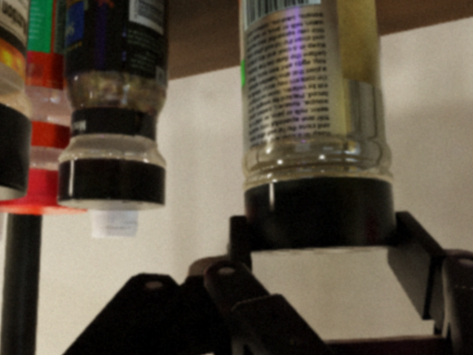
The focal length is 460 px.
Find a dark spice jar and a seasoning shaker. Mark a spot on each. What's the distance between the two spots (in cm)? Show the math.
Dark spice jar: pixel (122, 81), depth ≈ 21.7 cm
Seasoning shaker: pixel (310, 12), depth ≈ 15.2 cm
Gap in the image plane ≈ 8.3 cm
Depth gap = 21.7 - 15.2 = 6.5 cm
Distance = sqrt(gap in the image plane^2 + depth gap^2) = sqrt(8.3^2 + 6.5^2) = 10.5 cm
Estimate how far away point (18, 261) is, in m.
0.40
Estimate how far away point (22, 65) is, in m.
0.14
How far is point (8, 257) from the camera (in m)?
0.41
